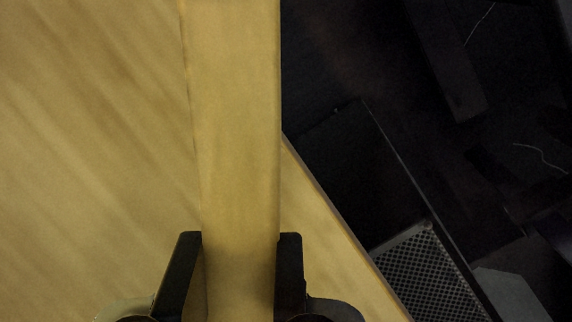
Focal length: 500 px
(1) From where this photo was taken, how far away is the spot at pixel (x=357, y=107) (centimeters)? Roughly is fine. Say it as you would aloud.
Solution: ninety-two centimetres
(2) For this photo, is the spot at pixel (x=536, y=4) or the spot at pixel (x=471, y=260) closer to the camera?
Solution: the spot at pixel (x=536, y=4)
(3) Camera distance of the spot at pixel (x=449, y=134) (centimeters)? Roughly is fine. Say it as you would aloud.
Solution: one hundred one centimetres
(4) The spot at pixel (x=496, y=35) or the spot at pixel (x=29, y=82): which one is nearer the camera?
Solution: the spot at pixel (x=29, y=82)
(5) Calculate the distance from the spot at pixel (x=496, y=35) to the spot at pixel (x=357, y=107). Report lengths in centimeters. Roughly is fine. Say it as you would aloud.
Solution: thirty centimetres
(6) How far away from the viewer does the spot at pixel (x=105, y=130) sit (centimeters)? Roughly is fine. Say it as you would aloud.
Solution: eighteen centimetres
